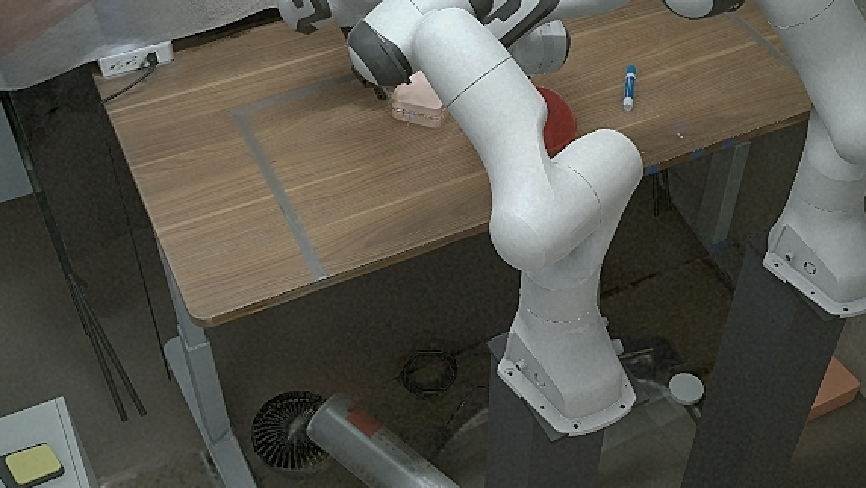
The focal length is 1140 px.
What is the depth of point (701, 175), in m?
3.156
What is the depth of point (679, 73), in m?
2.251
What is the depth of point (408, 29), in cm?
153.3
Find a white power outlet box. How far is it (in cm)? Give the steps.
Position in the image: (162, 50)
Edge pixels: (100, 69), (172, 50)
Size in the image = √((172 − 100)² + (69 − 50)²) = 74 px
Physical size ≈ 14.2 cm
Distance = focal length × physical size / size in the image = 1140 × 14.2 / 74 = 218.8 cm
